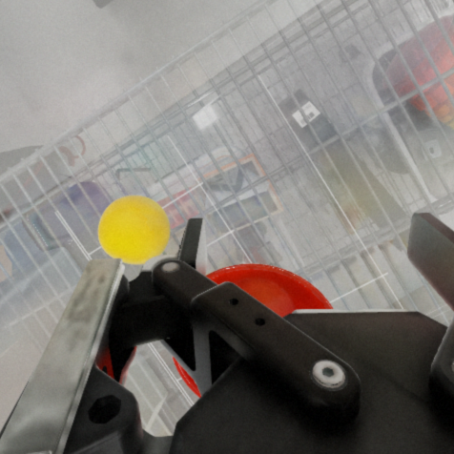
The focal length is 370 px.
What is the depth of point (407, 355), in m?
0.079
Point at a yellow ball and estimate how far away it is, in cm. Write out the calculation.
Position in the image: (141, 239)
Edges: (98, 229), (169, 229)
Span in pixels = 169 - 98 = 71 px
True span: about 6.5 cm
Distance from the camera = focal length * true span / span in pixels = 370 * 6.5 / 71 = 33.9 cm
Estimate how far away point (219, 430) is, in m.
0.065
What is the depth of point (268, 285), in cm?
37.9
